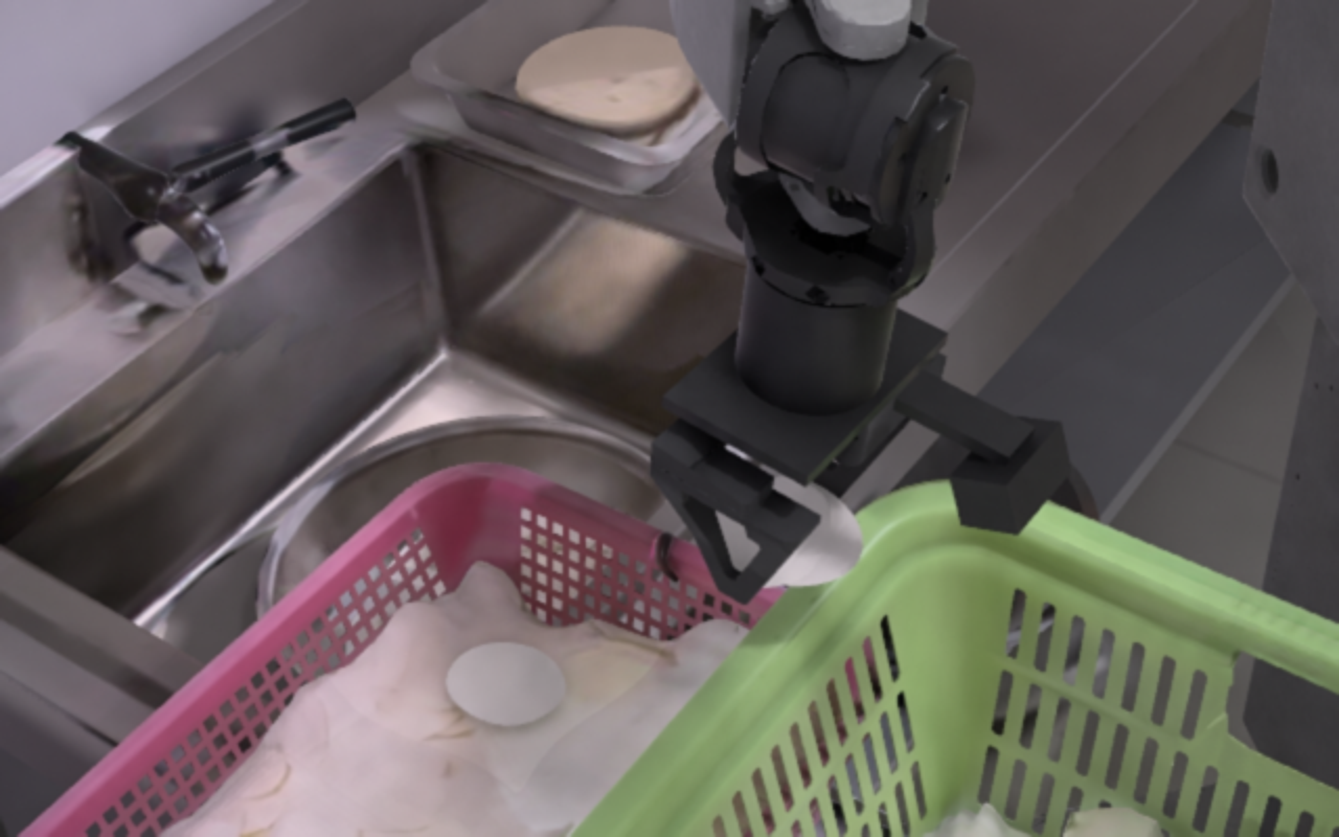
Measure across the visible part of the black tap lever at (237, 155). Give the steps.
True size ≈ 14.3 cm
Endpoints: (169, 184), (353, 106)
Apparent size = sqrt((353 - 169)^2 + (184 - 106)^2) = 200 px
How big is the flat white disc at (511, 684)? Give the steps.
True size ≈ 6.3 cm
Endpoints: (446, 684), (564, 684)
Apparent size = 564 - 446 = 118 px
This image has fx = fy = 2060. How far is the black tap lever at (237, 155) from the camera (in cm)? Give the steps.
Depth = focal length * true size / apparent size = 2060 * 14.3 / 200 = 147.3 cm
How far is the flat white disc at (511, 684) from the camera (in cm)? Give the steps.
Depth = focal length * true size / apparent size = 2060 * 6.3 / 118 = 110.0 cm
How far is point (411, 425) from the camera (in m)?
1.74
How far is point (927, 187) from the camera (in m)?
0.69
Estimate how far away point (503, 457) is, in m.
1.66
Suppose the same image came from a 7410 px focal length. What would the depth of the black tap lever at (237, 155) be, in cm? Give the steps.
Depth = focal length * true size / apparent size = 7410 * 14.3 / 200 = 529.8 cm
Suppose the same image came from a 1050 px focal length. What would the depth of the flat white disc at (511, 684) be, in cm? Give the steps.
Depth = focal length * true size / apparent size = 1050 * 6.3 / 118 = 56.1 cm
